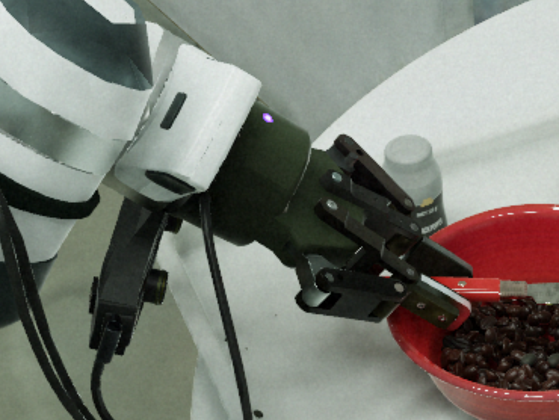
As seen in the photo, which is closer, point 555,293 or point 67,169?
point 67,169

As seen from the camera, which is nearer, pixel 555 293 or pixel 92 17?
pixel 92 17

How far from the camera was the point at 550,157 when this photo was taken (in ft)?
4.413

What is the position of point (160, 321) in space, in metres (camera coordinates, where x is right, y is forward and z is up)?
(-0.135, 2.383, -0.126)

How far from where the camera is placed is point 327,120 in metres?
2.512

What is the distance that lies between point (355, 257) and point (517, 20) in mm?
403

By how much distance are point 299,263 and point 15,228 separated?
210 mm

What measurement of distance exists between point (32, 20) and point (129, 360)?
1.399m

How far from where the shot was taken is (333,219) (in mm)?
1116

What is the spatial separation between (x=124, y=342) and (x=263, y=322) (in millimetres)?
156

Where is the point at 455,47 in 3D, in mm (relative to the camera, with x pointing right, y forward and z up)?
(124, 1465, 114)

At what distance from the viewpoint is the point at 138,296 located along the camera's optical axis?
3.643 ft

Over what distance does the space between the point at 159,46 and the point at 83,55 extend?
12.0 centimetres

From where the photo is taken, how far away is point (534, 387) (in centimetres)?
115.7

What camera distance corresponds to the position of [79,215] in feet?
3.282

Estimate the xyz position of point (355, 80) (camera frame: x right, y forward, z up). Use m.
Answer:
(0.087, 2.391, 0.148)

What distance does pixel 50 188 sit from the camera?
3.215ft

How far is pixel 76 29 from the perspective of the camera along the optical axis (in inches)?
37.95

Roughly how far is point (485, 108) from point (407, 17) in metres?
0.815

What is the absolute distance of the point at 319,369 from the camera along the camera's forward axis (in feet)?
3.982
